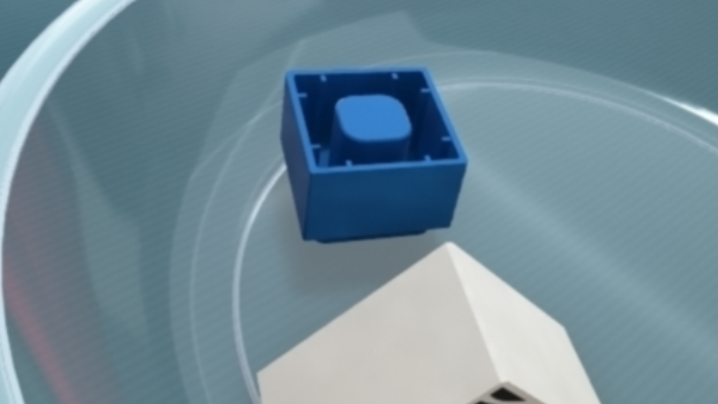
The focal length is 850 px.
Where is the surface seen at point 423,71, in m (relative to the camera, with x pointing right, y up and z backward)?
(0.014, 0.029, -0.187)

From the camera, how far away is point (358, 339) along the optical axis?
14.4 centimetres

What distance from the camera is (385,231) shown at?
177mm

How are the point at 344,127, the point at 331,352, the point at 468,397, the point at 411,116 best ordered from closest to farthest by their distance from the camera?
the point at 468,397 < the point at 331,352 < the point at 344,127 < the point at 411,116

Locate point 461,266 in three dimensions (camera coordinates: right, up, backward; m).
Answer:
(0.017, -0.011, -0.139)

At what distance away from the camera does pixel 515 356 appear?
0.134 meters

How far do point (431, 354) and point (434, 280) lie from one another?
0.040 feet

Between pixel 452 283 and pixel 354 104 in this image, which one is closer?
pixel 452 283

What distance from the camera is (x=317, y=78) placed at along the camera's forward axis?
0.183m

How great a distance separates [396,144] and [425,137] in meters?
0.019

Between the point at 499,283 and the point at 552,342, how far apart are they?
0.055ft

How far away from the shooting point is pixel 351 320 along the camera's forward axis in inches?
5.80

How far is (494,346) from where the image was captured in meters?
0.128

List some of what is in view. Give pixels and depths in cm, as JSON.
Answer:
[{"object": "blue building block", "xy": [344, 141], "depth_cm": 17.1}, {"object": "triangle block", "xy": [479, 365], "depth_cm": 12.7}]

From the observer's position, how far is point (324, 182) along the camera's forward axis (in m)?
0.162

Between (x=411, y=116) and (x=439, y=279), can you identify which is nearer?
(x=439, y=279)

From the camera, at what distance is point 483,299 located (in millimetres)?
138
